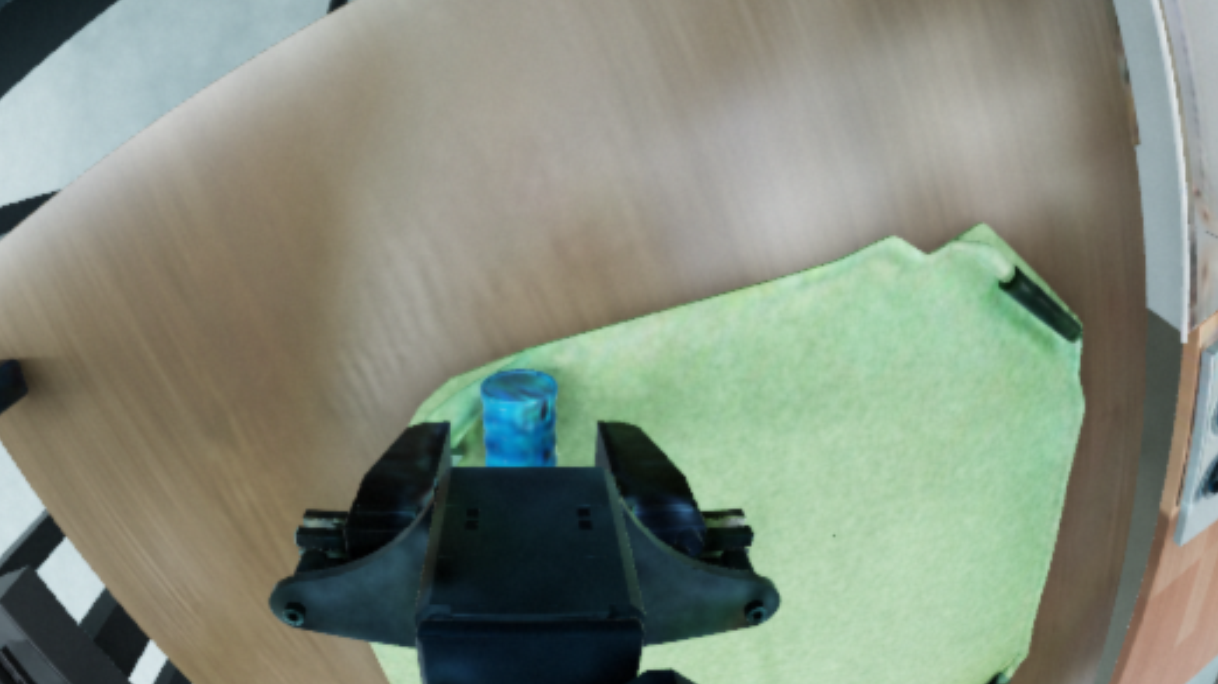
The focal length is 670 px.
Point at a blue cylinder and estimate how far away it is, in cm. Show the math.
Location: (533, 444)
Opposite edges: (483, 417), (557, 417)
Span in the image = 557 − 483 = 74 px
Physical span ≈ 2.1 cm
Depth = focal length × physical span / span in the image = 670 × 2.1 / 74 = 19.0 cm
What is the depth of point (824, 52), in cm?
17.4
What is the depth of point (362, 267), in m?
0.194
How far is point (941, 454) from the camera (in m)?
0.215
